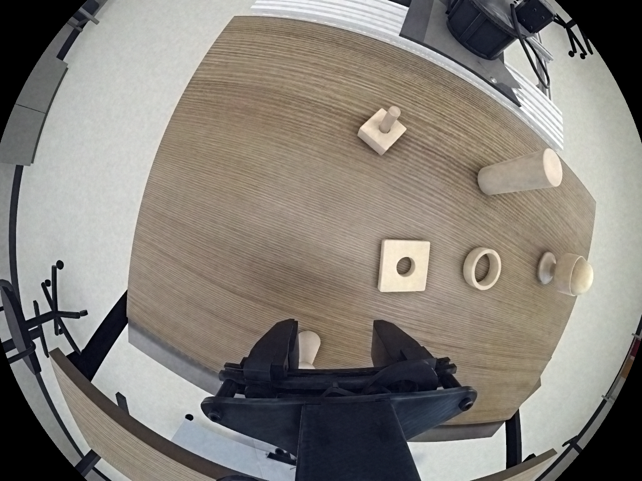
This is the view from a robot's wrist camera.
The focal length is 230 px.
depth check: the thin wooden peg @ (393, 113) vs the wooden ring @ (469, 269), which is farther The wooden ring.
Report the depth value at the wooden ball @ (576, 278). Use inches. 5.2 inches.
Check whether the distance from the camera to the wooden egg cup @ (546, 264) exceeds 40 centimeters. No.
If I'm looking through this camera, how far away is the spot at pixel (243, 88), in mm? 188 millimeters.
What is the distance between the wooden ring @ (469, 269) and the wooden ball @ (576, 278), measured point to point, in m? 0.141 meters.
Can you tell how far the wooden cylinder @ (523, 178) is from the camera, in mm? 128 millimeters.
